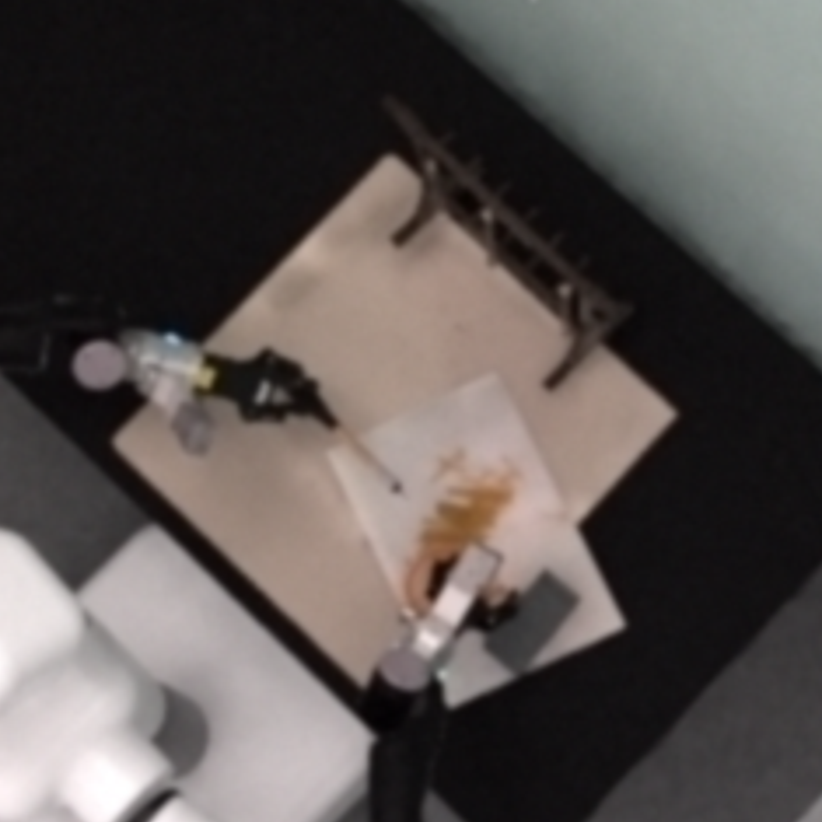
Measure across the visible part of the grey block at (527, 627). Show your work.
True size ~ 11.7 cm
Opposite edges: (500, 662), (562, 584)
Size in pixels = sqrt((562 - 500)**2 + (662 - 584)**2) = 100 px
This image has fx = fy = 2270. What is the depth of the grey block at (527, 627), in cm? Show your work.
Distance = focal length * true size / size in pixels = 2270 * 11.7 / 100 = 265.6 cm
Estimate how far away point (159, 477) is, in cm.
277.9
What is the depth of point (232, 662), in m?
3.21
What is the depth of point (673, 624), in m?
2.71
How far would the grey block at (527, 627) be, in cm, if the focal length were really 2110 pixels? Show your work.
Distance = focal length * true size / size in pixels = 2110 * 11.7 / 100 = 246.9 cm
